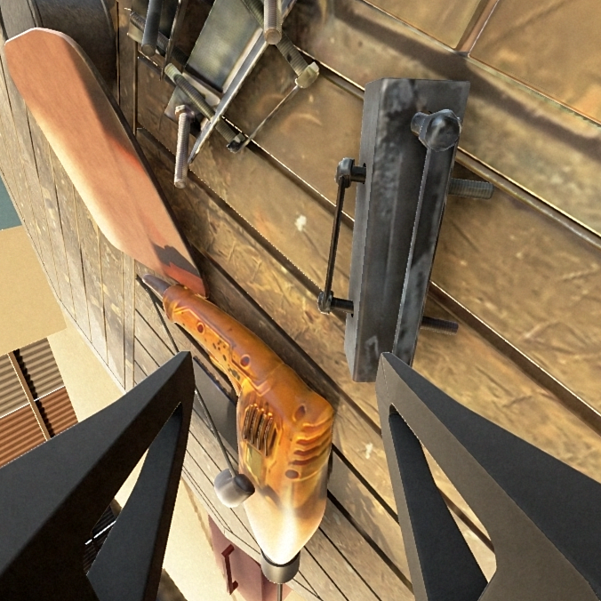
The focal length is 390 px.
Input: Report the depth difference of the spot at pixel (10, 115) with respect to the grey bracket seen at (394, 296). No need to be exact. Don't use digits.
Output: thirty-eight centimetres
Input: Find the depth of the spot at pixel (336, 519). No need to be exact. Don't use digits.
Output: thirty-eight centimetres
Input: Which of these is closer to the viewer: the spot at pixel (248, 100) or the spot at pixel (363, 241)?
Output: the spot at pixel (363, 241)
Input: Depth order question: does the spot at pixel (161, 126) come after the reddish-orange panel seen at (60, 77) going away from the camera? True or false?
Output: true
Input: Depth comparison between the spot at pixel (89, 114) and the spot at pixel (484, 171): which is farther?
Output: the spot at pixel (89, 114)
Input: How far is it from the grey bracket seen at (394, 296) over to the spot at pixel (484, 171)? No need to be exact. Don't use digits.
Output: seven centimetres
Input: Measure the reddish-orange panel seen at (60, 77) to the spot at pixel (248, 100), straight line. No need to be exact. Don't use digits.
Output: fourteen centimetres
